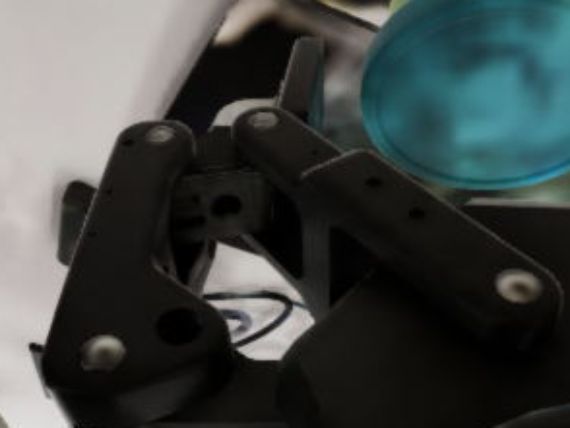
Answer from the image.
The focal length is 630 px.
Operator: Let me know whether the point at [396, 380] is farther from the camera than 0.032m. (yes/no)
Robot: Yes.
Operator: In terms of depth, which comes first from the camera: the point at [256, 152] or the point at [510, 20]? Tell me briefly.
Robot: The point at [256, 152] is the nearer one.
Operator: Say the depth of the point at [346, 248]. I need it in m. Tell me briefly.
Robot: Roughly 0.101m.
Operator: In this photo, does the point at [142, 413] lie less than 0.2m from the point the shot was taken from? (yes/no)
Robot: Yes.
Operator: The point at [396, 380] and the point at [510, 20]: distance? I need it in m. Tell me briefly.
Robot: They're about 0.092m apart.
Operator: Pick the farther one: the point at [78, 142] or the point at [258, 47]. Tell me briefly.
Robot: The point at [78, 142], it's more distant.
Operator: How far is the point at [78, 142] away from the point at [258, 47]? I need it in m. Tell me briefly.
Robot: About 0.130m apart.
